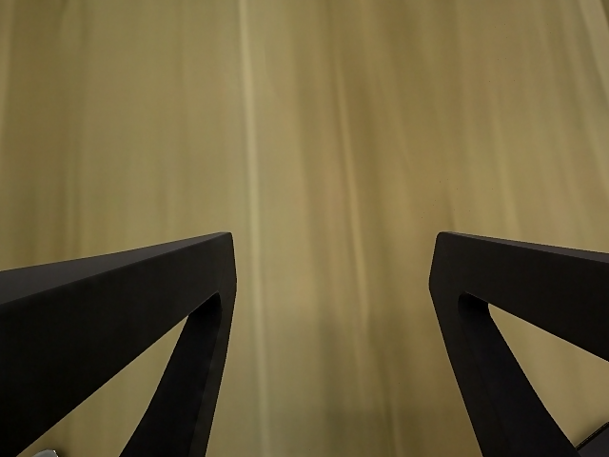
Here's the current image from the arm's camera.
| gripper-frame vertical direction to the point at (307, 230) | down |
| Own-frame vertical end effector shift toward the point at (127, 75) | up |
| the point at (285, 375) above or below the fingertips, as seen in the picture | below |
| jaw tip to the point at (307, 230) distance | 8.3 centimeters |
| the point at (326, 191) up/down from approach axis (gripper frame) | 1.5 centimeters down |
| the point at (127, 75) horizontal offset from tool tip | 10.3 centimeters left |
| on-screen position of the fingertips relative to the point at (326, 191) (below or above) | below |
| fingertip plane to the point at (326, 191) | 8.7 centimeters |
